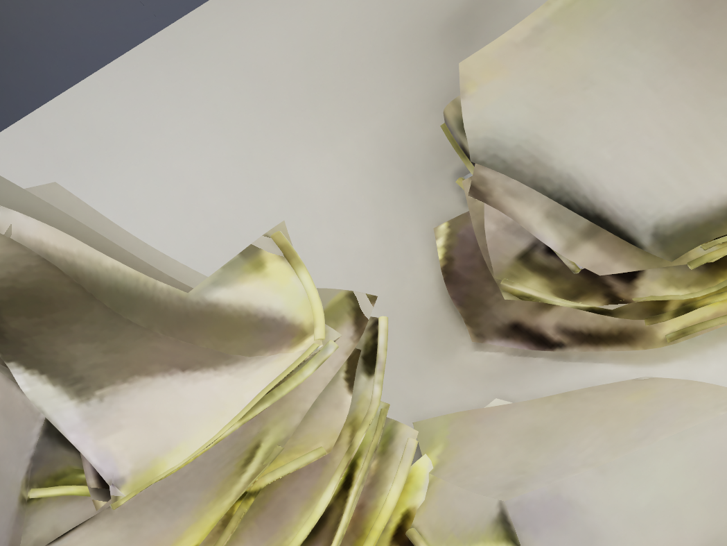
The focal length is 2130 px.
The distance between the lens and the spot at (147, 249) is 162 cm.
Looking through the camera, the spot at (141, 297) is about 151 cm away.
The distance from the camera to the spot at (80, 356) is 148 cm.
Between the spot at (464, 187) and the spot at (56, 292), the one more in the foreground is the spot at (56, 292).
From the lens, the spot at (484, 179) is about 185 cm away.
